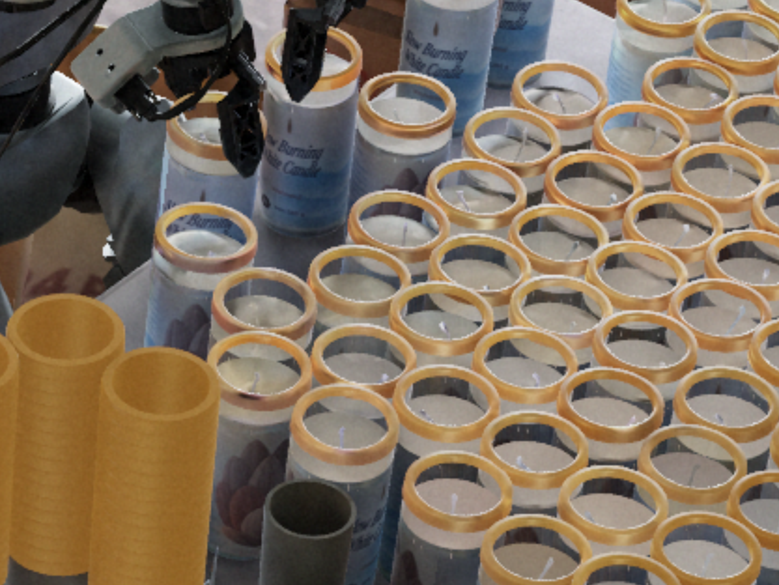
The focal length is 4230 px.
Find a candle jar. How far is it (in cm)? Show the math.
Location: (370, 363)
Opposite edges: (312, 351), (410, 370)
Size in pixels = sqrt((410 - 312)**2 + (370 - 351)**2) = 100 px
True size ~ 6.5 cm
Distance = focal length * true size / size in pixels = 4230 * 6.5 / 100 = 274.9 cm
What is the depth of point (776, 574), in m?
2.65
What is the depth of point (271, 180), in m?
3.05
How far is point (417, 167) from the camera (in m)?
2.96
